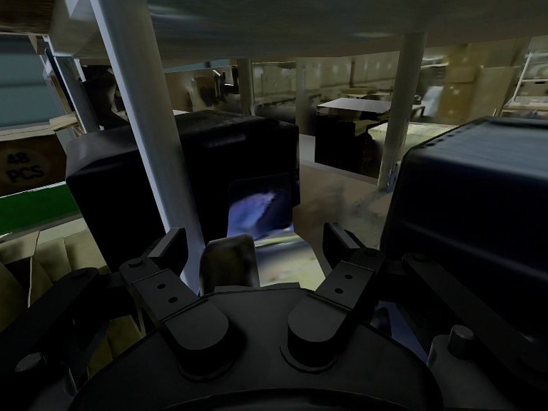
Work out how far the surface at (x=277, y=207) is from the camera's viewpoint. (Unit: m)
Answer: 0.276 meters from the camera.
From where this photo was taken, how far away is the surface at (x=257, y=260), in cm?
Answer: I'd say 17.4 centimeters.
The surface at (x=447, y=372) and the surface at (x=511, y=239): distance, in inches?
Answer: About 7.2 inches.
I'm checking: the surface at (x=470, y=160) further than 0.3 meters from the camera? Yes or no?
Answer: No
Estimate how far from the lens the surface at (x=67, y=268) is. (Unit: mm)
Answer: Approximately 561 millimeters.
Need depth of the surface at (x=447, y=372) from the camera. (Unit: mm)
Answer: Roughly 62 millimeters.
